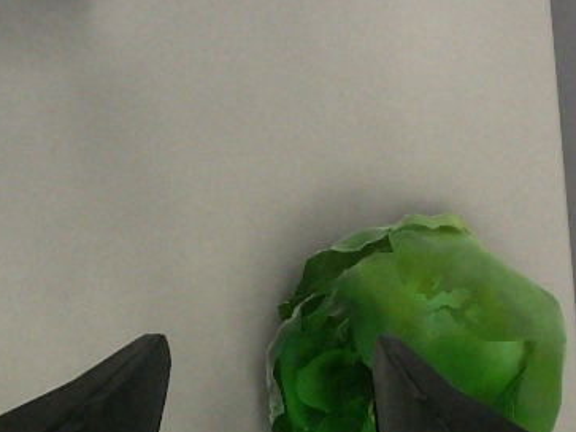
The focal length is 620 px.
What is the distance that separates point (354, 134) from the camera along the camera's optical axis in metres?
0.300

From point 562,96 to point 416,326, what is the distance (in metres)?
0.231

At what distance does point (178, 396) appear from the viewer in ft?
0.871

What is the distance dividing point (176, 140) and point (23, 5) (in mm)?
73

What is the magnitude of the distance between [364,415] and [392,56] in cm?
17.4

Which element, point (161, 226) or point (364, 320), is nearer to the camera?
point (364, 320)

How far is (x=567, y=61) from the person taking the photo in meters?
0.377

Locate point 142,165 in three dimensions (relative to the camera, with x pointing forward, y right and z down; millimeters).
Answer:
(254, -59, -20)

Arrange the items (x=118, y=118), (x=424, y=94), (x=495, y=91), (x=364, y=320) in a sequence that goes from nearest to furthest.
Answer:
1. (x=364, y=320)
2. (x=118, y=118)
3. (x=424, y=94)
4. (x=495, y=91)

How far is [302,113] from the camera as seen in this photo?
0.287 metres

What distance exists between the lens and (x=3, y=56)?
0.755 ft

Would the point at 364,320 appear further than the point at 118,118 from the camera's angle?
No

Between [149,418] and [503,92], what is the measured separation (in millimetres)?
282

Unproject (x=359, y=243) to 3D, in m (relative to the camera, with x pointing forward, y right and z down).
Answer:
(0.262, 0.030, 0.012)

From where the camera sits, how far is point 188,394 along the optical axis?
0.267m

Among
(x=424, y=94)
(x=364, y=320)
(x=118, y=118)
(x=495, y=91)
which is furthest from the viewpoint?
(x=495, y=91)

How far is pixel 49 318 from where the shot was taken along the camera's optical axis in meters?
0.240

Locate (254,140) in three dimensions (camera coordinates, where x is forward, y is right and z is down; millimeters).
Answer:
(277, -14, -33)

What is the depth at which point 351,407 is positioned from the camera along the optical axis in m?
0.245

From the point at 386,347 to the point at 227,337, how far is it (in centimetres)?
15.2

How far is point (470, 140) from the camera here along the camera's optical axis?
334mm

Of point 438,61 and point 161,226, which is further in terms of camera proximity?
point 438,61

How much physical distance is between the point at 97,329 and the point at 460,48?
0.742ft
